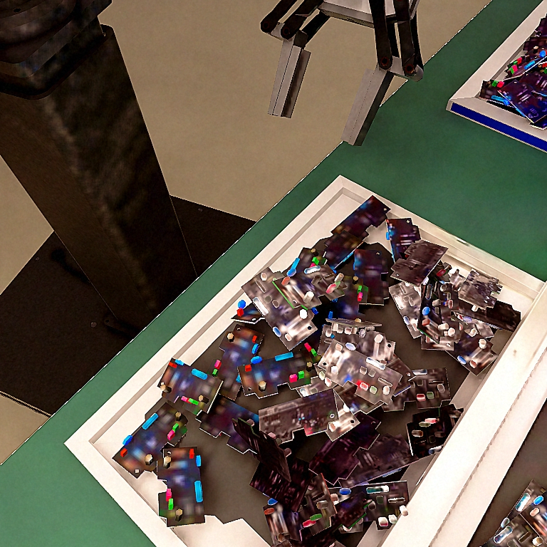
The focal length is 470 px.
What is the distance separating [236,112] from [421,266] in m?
1.634

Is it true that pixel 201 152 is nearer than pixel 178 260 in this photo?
No

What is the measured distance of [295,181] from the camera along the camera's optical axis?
5.737 feet

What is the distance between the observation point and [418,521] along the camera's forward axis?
40.8cm

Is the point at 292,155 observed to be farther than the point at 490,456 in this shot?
Yes

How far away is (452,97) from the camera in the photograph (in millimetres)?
743

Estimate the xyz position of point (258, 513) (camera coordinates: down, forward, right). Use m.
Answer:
(0.232, 0.450, -0.014)

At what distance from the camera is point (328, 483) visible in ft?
1.515

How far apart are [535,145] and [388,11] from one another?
474 millimetres

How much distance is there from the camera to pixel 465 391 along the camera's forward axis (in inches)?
19.86

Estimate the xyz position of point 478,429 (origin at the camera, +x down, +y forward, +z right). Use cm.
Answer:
(15.0, 44.8, 19.7)

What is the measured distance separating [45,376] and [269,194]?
3.401 feet

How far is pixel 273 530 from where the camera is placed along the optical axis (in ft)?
1.381

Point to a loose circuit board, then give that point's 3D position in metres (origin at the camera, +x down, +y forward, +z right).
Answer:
(308, 280), at (0.007, 0.450, 0.033)

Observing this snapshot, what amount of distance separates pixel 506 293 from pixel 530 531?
0.852 ft

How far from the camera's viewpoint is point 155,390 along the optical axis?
0.521 meters

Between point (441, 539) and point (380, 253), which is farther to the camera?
point (380, 253)

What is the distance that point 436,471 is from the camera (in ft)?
1.406
